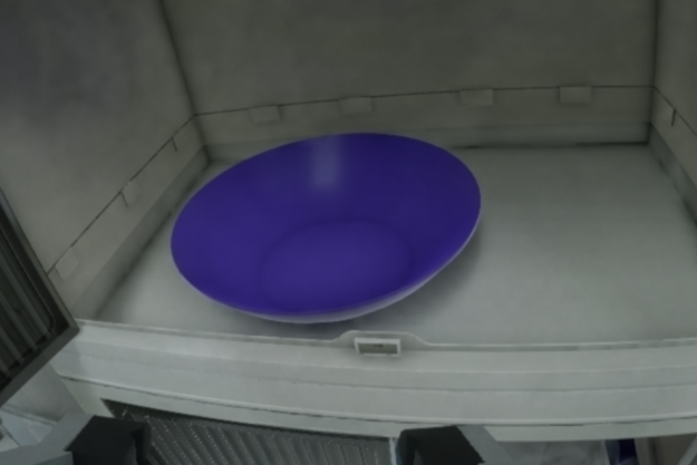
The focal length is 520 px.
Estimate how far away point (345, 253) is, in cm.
36.1
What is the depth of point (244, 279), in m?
0.349
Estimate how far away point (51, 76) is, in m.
0.330
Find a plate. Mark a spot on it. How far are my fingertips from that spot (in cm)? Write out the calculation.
Where the fingertips would meet: at (274, 460), depth ≈ 8.7 cm
Plate: at (316, 254), depth ≈ 36.8 cm
Forward = object depth - fingertip depth = 36.8 - 8.7 = 28.1 cm
Right of the fingertips ≈ 2.7 cm
Down from the fingertips ≈ -1.5 cm
Distance = √(forward² + right² + down²) = √(28.1² + 2.7² + (-1.5)²) = 28.3 cm
